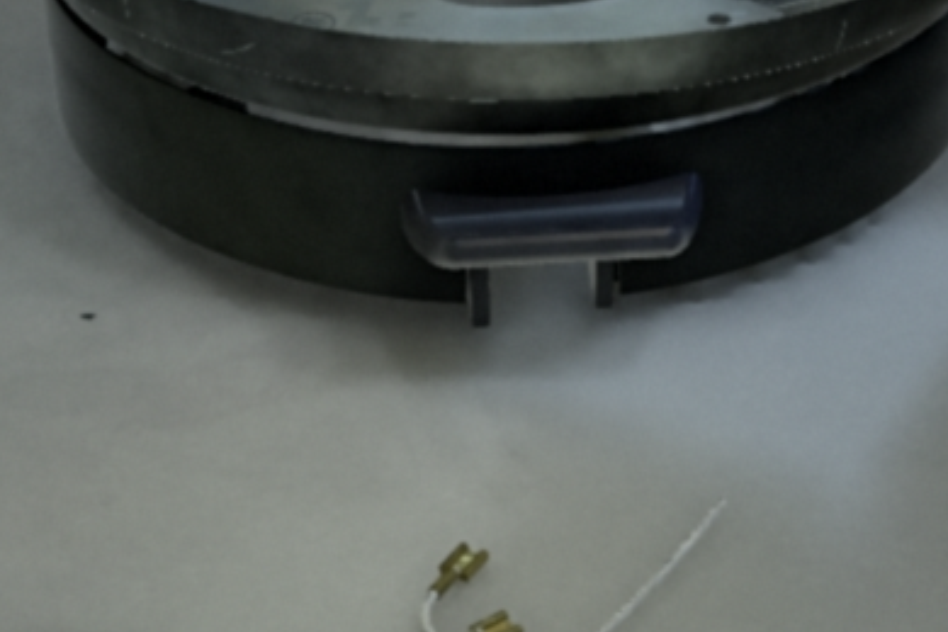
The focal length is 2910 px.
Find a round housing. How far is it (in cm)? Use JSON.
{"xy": [202, 195], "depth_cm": 62.1}
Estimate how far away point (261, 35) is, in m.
0.572
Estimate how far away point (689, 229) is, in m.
0.584
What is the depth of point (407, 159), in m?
0.590
